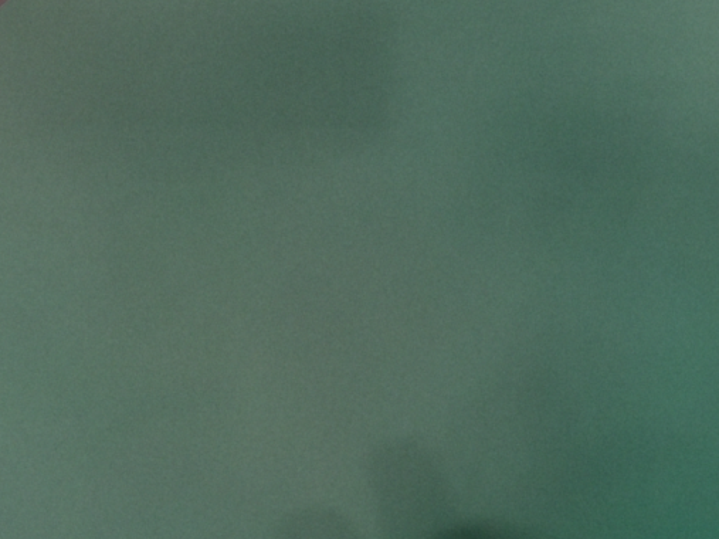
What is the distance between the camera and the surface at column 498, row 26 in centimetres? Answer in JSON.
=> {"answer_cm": 29.9}
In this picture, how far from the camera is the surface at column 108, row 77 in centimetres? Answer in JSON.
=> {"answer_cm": 31.1}
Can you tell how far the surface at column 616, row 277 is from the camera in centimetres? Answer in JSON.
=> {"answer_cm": 31.8}
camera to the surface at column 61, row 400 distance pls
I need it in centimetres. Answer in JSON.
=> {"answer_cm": 34.2}
